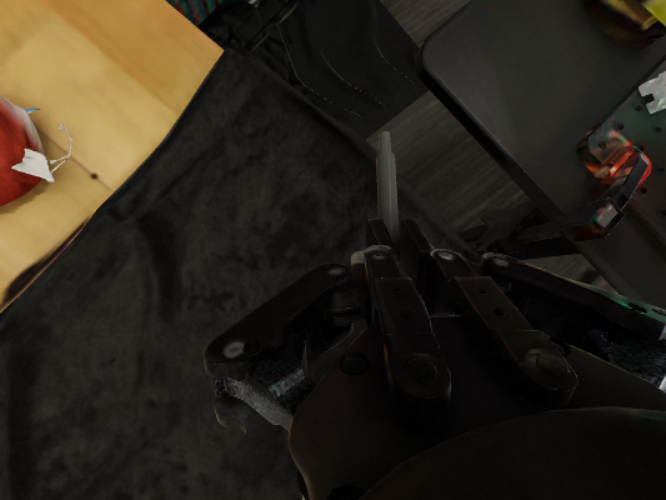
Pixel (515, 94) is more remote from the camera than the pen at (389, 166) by 11.5 cm.
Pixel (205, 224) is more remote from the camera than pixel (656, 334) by 17.1 cm.
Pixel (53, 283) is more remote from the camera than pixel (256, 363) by 15.7 cm.
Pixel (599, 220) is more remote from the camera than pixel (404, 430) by 16.7 cm.
